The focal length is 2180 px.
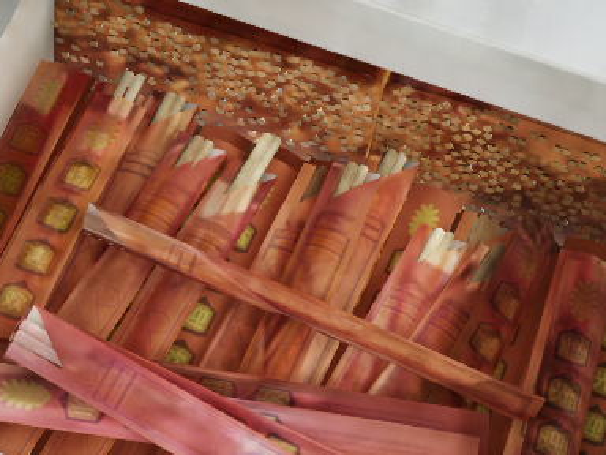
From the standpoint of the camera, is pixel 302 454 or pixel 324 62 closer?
pixel 302 454

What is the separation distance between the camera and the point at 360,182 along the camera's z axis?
3.400 feet

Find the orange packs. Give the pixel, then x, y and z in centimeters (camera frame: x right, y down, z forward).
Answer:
(198,261), at (-4.7, 1.5, 97.7)

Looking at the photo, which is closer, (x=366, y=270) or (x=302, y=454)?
(x=302, y=454)

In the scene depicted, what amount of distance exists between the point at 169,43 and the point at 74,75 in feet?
0.169

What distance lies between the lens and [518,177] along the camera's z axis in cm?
104.3

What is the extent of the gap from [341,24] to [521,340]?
0.184m

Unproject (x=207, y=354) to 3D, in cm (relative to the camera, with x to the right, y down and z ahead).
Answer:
(-4.3, 5.8, 99.1)

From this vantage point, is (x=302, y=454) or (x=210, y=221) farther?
(x=210, y=221)

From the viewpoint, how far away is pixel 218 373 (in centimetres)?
96.4

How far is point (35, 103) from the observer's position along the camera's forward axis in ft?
3.437

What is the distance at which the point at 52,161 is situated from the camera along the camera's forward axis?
3.379ft

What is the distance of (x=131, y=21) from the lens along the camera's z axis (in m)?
1.045

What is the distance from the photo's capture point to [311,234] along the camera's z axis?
1.018m

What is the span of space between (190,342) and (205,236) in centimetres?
5.5

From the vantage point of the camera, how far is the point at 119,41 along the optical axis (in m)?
1.061

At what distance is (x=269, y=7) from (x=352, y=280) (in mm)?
139

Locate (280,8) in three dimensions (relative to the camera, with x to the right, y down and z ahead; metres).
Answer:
(-0.010, -0.096, 0.955)
